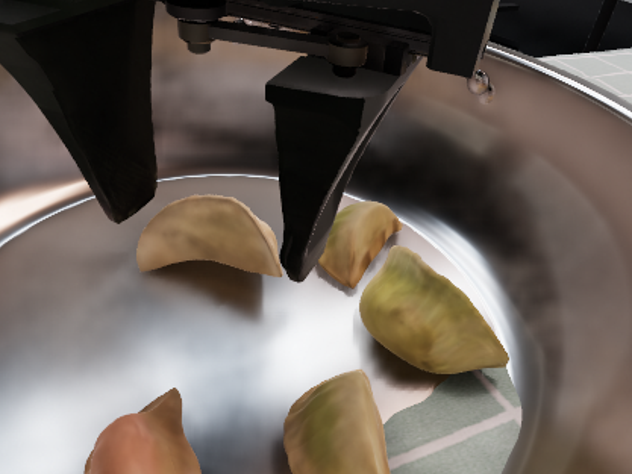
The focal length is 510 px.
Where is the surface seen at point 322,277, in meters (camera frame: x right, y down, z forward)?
(0.002, 0.017, 0.202)

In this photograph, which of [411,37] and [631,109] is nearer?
[411,37]

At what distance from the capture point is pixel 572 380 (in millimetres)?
155

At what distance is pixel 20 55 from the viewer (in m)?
0.136

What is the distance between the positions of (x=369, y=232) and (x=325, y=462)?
10.0 cm

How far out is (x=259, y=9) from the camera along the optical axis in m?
0.127

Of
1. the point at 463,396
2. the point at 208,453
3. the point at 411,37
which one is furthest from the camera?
the point at 463,396

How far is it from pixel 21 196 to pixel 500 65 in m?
0.203

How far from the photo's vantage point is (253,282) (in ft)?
0.643

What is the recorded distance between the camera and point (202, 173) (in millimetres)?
256

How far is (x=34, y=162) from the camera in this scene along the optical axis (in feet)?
0.733

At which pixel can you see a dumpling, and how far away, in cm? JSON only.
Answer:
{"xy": [347, 468], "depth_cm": 12.2}

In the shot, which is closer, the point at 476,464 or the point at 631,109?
the point at 476,464

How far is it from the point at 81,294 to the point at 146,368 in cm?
4.4

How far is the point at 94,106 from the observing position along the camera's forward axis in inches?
6.17

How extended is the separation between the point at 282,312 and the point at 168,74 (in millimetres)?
136

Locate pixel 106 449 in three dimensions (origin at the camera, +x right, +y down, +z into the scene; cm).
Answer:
(-4.9, 5.0, 11.6)

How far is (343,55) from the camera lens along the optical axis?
0.108 m
